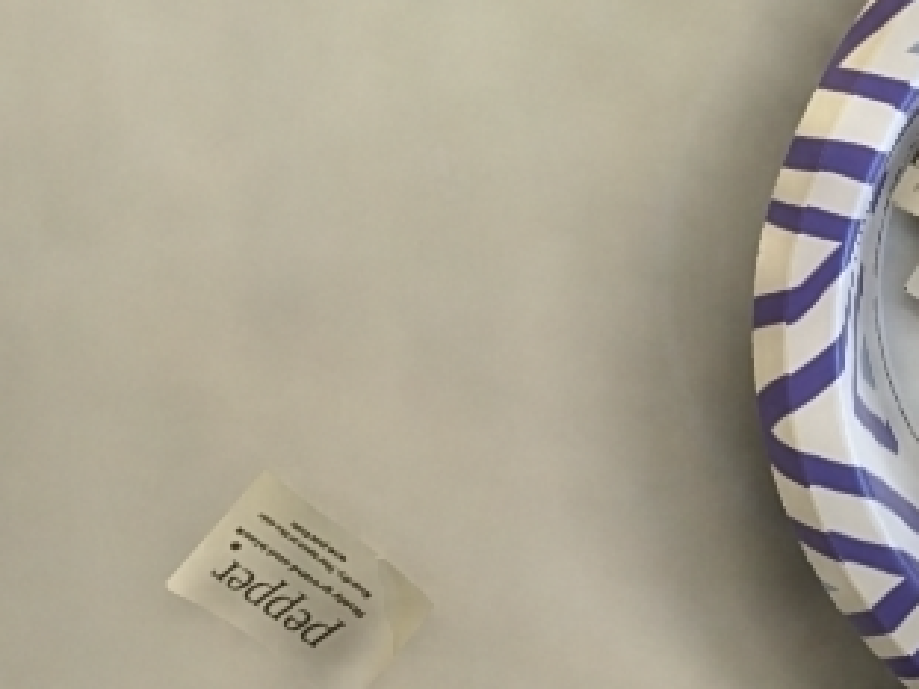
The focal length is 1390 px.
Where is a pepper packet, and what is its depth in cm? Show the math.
Location: (291, 578)
Edges: (215, 528), (389, 659)
Size in the image = sqrt((389 - 215)^2 + (659 - 528)^2) = 218 px
True size ≈ 3.8 cm
Depth = focal length * true size / size in the image = 1390 * 3.8 / 218 = 24.2 cm
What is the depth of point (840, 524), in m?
0.201
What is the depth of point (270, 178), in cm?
23.4
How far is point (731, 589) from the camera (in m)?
0.239
